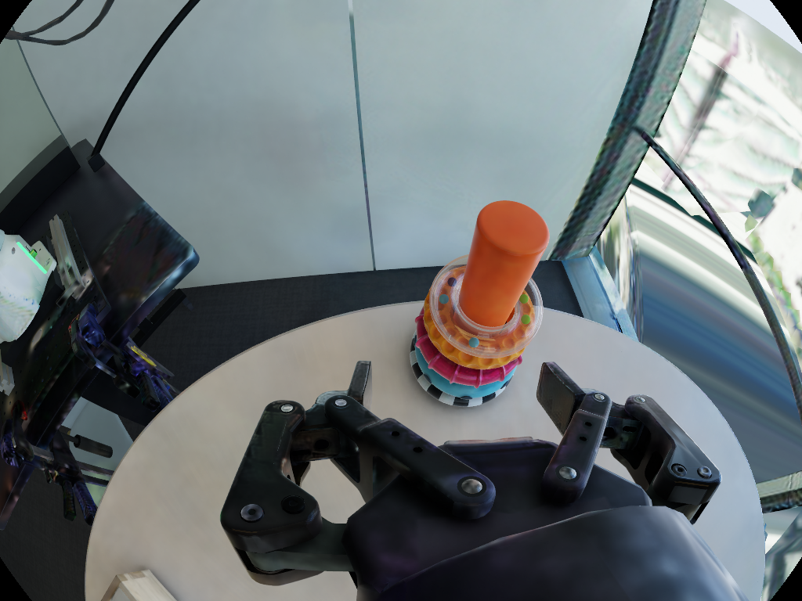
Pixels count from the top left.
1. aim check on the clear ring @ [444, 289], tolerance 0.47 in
No
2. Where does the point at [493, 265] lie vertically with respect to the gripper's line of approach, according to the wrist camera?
Up by 2.1 in
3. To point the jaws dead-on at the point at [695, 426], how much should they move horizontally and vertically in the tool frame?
Right by 13.2 in / down by 5.6 in
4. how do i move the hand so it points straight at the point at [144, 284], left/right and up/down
Left by 15.1 in / up by 0.3 in
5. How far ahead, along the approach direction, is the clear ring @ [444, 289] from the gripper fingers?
Roughly 2.4 in
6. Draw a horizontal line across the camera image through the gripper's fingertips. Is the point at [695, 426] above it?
No
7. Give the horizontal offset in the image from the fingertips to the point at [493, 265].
Right by 0.8 in
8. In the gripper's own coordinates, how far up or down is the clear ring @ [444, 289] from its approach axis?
Up by 1.1 in
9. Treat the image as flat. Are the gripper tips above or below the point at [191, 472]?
Above
